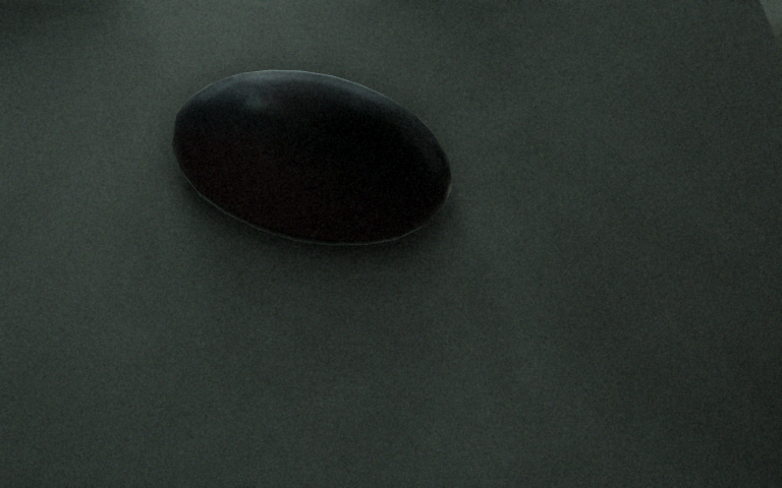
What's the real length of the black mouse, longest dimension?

3.8 inches

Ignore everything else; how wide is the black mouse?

2.4 inches

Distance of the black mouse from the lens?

13.9 inches

